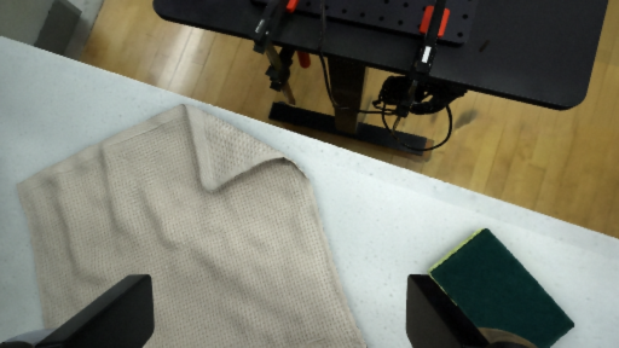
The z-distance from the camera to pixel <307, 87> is 1.24 meters.
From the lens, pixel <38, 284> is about 0.35 meters away.
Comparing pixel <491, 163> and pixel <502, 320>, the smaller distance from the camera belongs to pixel <502, 320>.
